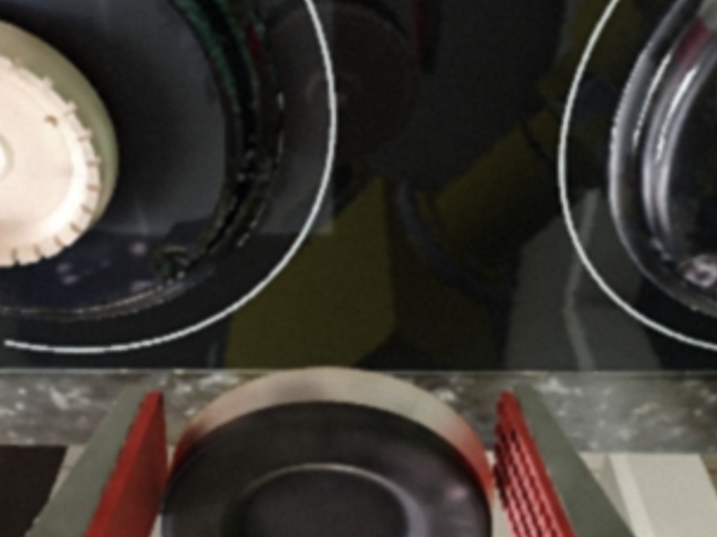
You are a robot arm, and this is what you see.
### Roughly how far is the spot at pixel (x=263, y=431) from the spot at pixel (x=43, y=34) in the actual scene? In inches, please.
5.1 inches

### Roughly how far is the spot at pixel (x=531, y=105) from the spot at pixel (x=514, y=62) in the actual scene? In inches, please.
0.6 inches

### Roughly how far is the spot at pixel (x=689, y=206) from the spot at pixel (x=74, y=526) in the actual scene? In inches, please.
7.9 inches

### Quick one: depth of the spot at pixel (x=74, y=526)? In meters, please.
0.126 meters

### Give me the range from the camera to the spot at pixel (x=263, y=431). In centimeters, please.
15.2 centimeters

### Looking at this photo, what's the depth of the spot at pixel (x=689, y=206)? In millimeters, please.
252 millimeters

